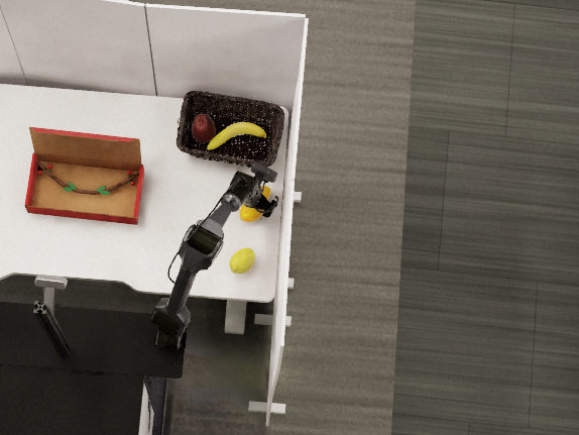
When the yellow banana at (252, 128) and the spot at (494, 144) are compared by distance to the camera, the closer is the yellow banana at (252, 128).
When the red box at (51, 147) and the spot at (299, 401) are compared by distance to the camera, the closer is the red box at (51, 147).
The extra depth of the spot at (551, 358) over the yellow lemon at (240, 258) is 0.8 metres.
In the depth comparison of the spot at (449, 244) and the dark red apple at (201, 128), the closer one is the dark red apple at (201, 128).
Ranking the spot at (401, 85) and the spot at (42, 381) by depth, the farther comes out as the spot at (401, 85).
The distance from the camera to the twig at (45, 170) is 4.5 metres.
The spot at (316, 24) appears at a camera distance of 5.5 metres.
